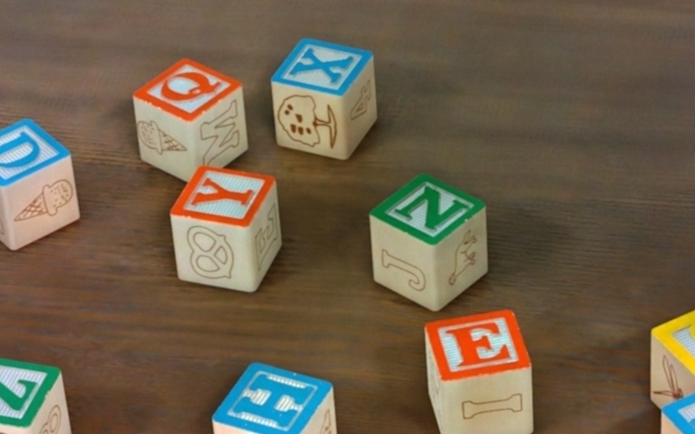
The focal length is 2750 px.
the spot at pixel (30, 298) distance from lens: 0.973m
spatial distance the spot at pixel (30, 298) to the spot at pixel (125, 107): 0.116m
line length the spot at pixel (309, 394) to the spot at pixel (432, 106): 0.202m
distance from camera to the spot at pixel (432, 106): 1.050m
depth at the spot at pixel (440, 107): 1.049m
